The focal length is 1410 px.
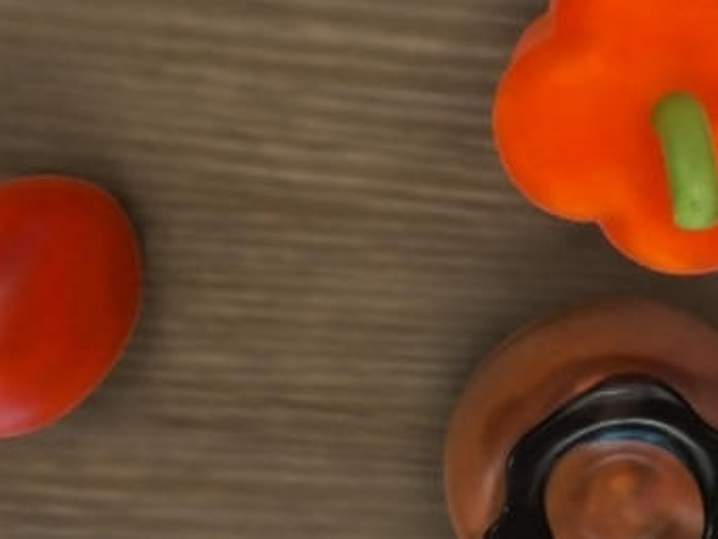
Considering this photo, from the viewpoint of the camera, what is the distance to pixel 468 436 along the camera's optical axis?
0.809 ft

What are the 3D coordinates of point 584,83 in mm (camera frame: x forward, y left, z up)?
(188, -30, 25)

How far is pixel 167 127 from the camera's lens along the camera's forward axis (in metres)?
0.257

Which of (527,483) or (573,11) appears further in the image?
(527,483)

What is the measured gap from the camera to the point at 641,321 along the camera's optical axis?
0.243 m

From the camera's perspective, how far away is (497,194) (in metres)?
0.253

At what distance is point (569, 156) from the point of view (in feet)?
0.624

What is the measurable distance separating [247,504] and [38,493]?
41mm

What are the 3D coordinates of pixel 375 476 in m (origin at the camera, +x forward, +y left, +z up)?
(0.275, -0.003, -0.040)

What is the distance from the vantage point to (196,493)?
28.0cm

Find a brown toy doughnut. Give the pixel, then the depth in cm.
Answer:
[666,470], 24.1 cm

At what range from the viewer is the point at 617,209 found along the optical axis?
19.5 centimetres

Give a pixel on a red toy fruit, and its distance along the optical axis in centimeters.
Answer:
[51,312], 23.6 centimeters

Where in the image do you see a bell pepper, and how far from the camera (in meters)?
(643, 68), 0.186 meters

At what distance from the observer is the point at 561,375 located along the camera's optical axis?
0.237m

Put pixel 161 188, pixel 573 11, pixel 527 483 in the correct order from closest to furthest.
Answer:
pixel 573 11
pixel 527 483
pixel 161 188

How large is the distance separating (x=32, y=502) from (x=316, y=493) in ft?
0.182

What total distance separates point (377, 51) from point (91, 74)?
51mm

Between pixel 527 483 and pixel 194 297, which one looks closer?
pixel 527 483
